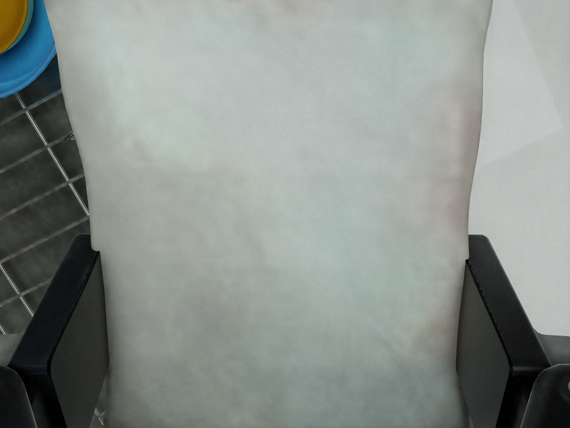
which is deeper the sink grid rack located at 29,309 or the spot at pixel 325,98 The sink grid rack located at 29,309 is more distant.
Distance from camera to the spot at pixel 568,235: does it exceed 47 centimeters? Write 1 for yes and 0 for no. 0
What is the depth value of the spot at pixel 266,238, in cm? It's 11.3 centimeters away.
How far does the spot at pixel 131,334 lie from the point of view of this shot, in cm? Approximately 12.0 centimeters.
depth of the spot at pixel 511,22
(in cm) Its depth is about 18.5 centimeters.
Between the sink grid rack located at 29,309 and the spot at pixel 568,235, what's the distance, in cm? 37.5 centimeters
